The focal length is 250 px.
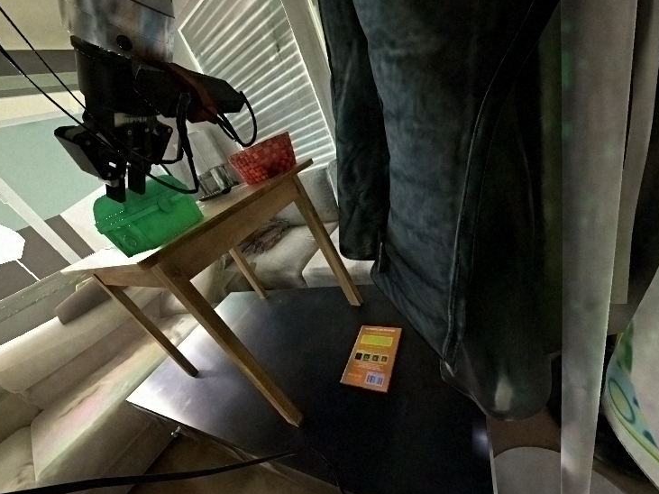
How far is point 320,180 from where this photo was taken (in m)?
1.692

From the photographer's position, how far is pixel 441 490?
43.0cm

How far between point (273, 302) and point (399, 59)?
109.4 cm

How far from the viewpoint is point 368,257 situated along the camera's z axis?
446mm

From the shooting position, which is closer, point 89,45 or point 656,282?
point 656,282

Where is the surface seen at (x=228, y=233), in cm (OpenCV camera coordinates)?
(-22.0, -3.0, 54.4)

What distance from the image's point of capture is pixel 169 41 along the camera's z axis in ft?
0.849

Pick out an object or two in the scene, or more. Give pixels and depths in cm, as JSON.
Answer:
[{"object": "scarf", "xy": [272, 235], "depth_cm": 186.3}, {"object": "orange book", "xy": [365, 356], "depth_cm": 70.8}, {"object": "red woven basket", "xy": [272, 159], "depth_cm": 64.3}, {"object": "pillow", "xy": [81, 297], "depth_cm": 149.8}]

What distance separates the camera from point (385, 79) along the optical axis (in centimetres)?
21.8

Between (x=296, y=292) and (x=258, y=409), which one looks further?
(x=296, y=292)

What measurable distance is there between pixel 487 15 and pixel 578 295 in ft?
0.904

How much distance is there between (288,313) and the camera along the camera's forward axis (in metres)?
1.044

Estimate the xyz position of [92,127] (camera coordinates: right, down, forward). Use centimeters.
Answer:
(-25.2, -12.7, 26.5)

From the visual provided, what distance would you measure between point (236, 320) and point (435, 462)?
0.935 metres

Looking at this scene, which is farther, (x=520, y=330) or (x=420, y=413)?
(x=420, y=413)

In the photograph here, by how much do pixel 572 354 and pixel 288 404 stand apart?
1.816ft

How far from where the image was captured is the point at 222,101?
0.959ft

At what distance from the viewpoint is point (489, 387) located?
0.359 metres
